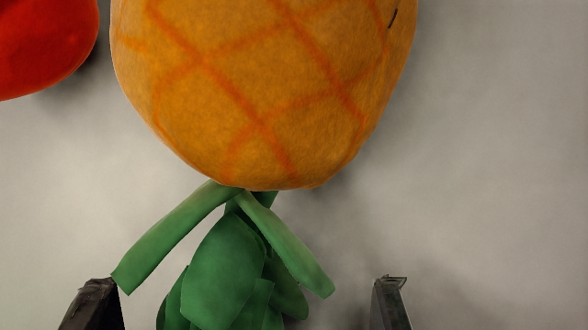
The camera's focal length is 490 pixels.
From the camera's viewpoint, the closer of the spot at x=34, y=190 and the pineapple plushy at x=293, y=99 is the pineapple plushy at x=293, y=99.
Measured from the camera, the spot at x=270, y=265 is 145 mm away.
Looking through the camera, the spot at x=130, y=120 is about 195 mm away.
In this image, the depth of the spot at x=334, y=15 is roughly 106 mm.
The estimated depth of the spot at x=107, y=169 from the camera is 195 mm.
